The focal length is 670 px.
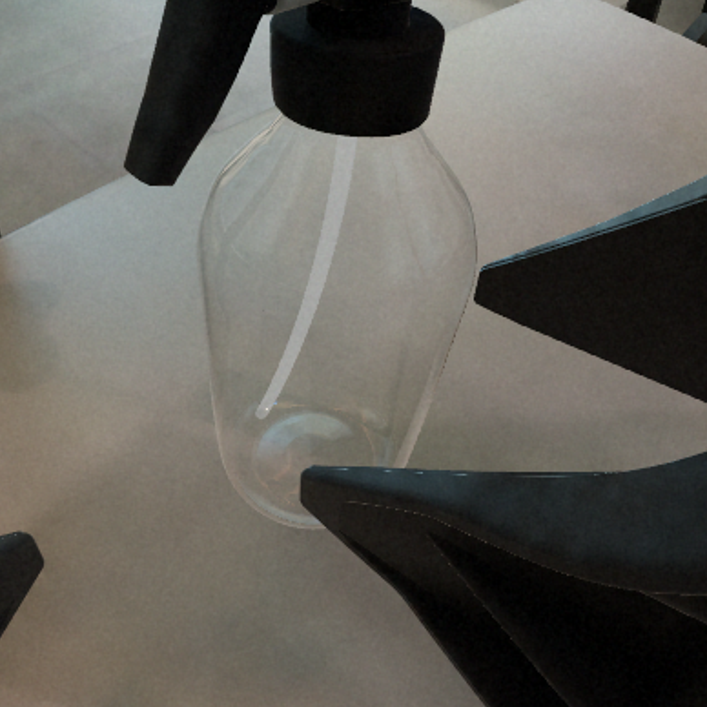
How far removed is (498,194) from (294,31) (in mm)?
244

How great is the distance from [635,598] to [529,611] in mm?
19

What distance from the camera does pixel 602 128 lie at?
0.390m

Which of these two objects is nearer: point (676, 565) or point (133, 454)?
point (676, 565)

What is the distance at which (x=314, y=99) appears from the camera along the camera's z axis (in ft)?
0.349

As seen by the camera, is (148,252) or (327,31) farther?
(148,252)

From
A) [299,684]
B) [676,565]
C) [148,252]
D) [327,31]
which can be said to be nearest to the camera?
[676,565]

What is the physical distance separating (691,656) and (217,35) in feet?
0.361

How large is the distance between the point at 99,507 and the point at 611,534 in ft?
0.573

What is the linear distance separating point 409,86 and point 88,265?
20.5cm

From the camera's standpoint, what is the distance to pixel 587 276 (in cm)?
15.6

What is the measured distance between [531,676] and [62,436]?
6.75 inches

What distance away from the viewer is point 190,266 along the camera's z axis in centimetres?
27.6

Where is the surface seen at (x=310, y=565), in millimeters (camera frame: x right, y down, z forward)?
(-12, 66, 201)

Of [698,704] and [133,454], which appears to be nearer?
[698,704]

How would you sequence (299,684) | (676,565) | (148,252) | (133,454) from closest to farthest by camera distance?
(676,565)
(299,684)
(133,454)
(148,252)

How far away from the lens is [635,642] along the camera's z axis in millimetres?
90

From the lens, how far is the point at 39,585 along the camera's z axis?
0.183 metres

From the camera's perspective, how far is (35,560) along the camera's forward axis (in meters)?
0.118

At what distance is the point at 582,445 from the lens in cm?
23.9

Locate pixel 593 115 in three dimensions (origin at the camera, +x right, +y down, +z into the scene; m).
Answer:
(0.158, -0.148, 0.399)

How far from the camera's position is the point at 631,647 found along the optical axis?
0.092 m

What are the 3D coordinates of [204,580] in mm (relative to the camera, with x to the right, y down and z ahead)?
(-43, 70, 194)
